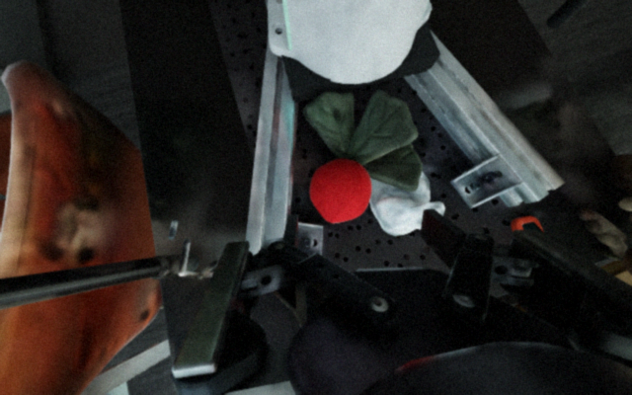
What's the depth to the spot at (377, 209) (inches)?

10.2 inches

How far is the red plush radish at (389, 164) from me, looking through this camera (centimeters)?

25.3 centimeters

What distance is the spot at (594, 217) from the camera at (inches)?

10.4 inches

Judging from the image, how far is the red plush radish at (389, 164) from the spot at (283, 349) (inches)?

8.8 inches

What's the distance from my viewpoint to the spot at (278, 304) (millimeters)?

258 millimeters

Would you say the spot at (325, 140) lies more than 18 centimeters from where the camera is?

yep

